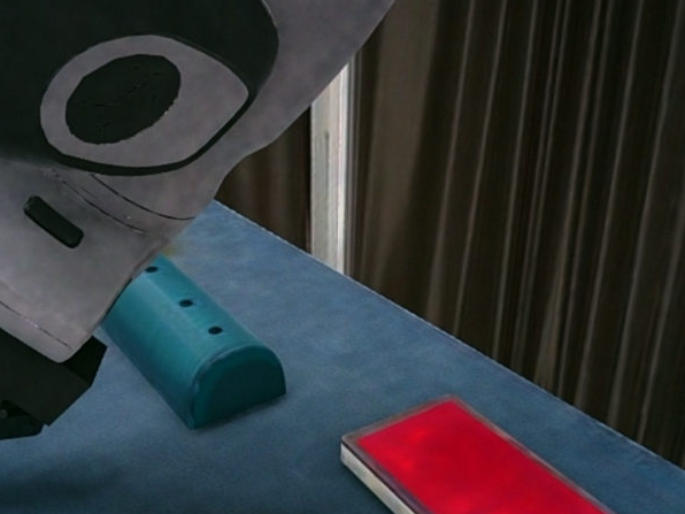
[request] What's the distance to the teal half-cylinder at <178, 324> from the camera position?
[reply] 494 mm.
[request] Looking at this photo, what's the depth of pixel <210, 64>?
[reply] 240 mm.
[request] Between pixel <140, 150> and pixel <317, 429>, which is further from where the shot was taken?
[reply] Pixel <317, 429>.
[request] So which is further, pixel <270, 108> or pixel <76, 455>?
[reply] Pixel <76, 455>.
